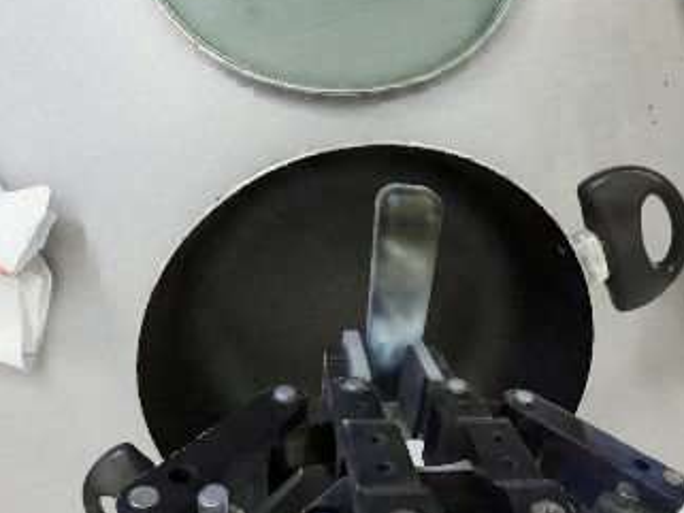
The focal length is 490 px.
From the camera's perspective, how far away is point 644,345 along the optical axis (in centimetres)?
37.0

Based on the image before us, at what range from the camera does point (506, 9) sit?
27.2 centimetres

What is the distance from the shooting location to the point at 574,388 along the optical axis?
25.5cm

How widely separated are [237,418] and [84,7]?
0.937 feet

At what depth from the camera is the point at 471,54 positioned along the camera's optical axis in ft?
0.954

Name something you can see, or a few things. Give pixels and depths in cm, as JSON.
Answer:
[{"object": "utensil", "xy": [397, 296], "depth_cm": 15.0}]

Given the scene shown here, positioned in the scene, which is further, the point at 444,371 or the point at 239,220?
the point at 239,220

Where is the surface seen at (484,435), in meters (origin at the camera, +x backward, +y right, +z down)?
(-0.098, 0.032, 0.038)

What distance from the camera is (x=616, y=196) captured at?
8.43 inches

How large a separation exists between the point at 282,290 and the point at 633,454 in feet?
0.815

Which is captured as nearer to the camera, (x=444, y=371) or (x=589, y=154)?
(x=444, y=371)

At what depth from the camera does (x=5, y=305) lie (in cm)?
28.8

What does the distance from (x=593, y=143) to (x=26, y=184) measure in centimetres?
39.7

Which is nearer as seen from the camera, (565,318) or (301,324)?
(565,318)

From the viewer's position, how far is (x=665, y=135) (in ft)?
1.045

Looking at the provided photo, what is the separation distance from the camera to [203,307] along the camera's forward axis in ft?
1.014

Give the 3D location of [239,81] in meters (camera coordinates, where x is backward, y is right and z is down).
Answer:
(-0.281, -0.060, -0.108)

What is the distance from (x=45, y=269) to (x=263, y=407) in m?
0.260
